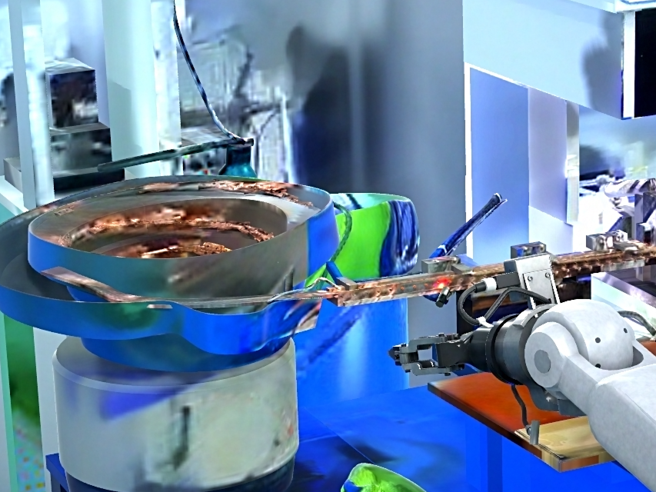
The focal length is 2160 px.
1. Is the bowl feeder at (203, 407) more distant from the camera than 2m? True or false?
true
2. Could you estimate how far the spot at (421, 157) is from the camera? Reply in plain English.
Maybe 3.68m.
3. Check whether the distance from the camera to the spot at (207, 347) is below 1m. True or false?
false
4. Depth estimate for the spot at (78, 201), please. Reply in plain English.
It's 2.90m away.
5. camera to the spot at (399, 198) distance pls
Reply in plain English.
3.28m, roughly.
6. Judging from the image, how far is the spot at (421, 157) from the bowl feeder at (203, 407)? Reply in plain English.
It's about 1.10m.
